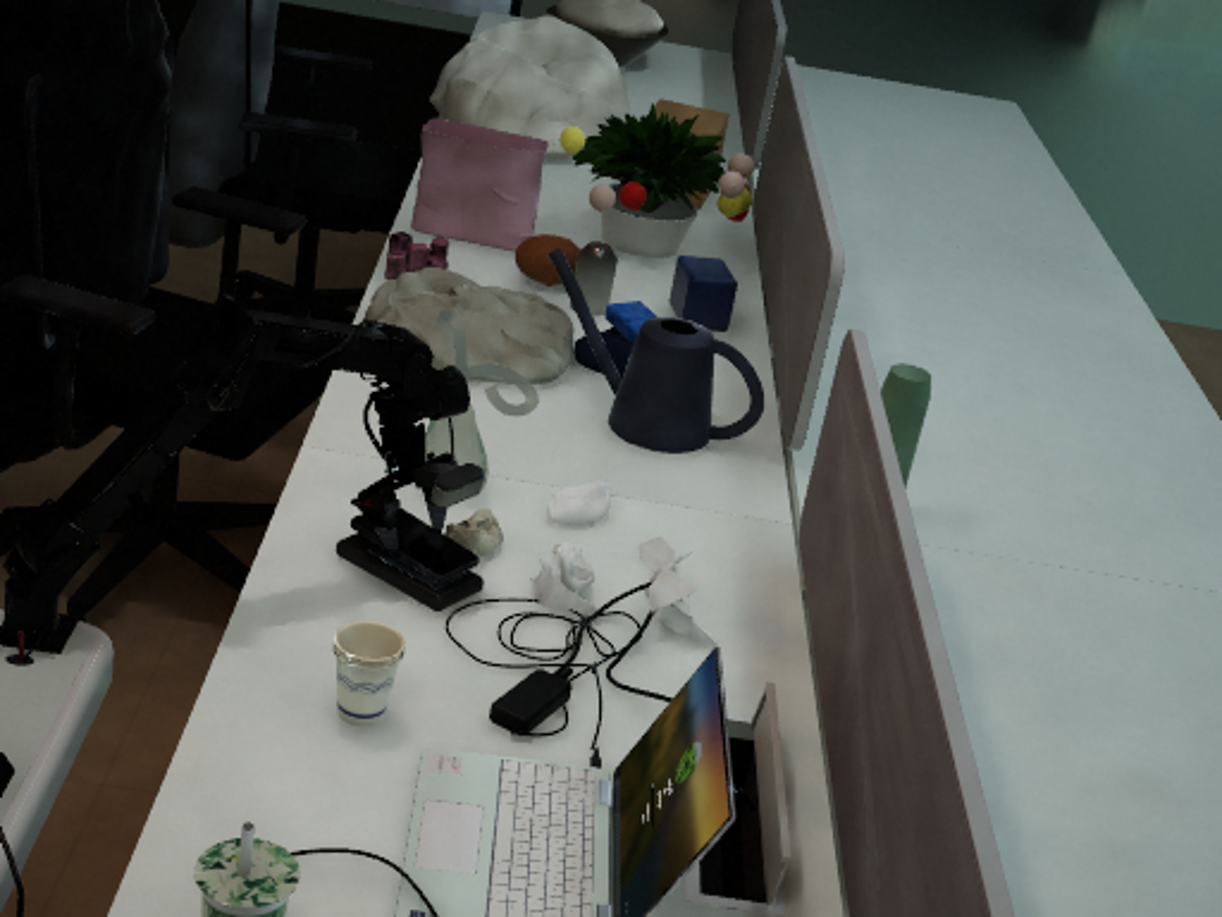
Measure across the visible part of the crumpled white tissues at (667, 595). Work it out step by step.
True span ≈ 5.9 cm
Endpoints: (649, 601), (694, 588)
Span in pixels = √((694 - 649)² + (601 - 588)²) = 47 px
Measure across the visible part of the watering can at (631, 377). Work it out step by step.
True span ≈ 18.3 cm
Endpoints: (608, 421), (664, 317)
Span in pixels = √((664 - 608)² + (421 - 317)²) = 118 px
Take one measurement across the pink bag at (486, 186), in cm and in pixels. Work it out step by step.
True span ≈ 22.7 cm
Endpoints: (420, 173), (538, 197)
Span in pixels = √((538 - 420)² + (197 - 173)²) = 120 px
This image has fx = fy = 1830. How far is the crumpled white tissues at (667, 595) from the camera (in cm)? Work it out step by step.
Depth = focal length · true span / span in pixels = 1830 · 5.9 / 47 = 229.7 cm
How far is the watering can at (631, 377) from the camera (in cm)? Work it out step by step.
Depth = focal length · true span / span in pixels = 1830 · 18.3 / 118 = 283.8 cm
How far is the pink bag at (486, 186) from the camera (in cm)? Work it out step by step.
Depth = focal length · true span / span in pixels = 1830 · 22.7 / 120 = 346.2 cm
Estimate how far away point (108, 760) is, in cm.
309.3
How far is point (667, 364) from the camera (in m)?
2.75
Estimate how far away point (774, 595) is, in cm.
246.0
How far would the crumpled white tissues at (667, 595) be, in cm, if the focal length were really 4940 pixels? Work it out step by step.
Depth = focal length · true span / span in pixels = 4940 · 5.9 / 47 = 620.1 cm
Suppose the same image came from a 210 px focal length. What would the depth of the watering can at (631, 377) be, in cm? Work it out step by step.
Depth = focal length · true span / span in pixels = 210 · 18.3 / 118 = 32.6 cm
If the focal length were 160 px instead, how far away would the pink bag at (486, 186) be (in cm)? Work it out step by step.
Depth = focal length · true span / span in pixels = 160 · 22.7 / 120 = 30.3 cm
